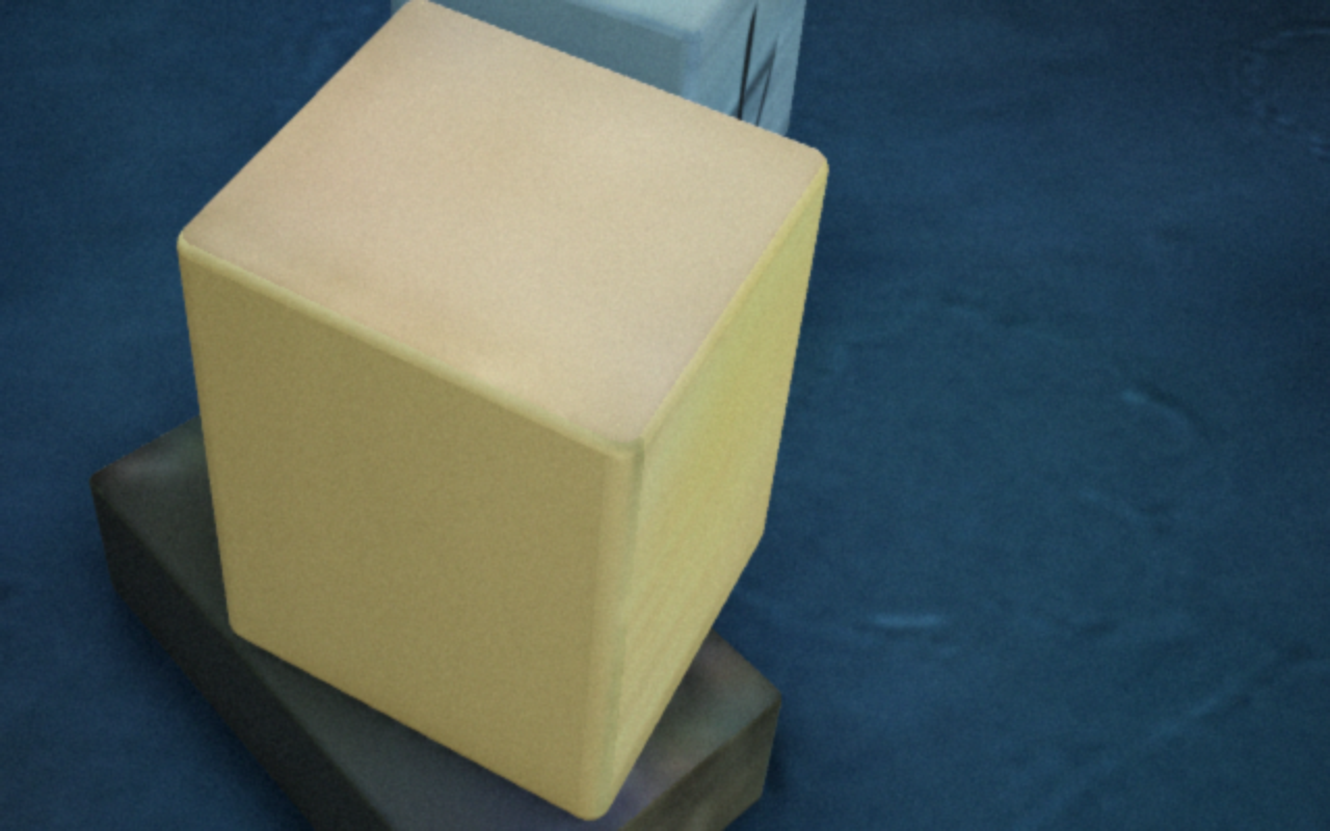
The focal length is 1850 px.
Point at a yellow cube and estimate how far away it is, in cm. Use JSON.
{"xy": [503, 539], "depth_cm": 24.0}
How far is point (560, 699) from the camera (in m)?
0.258
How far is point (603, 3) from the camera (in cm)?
35.8
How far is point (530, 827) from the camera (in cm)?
27.6
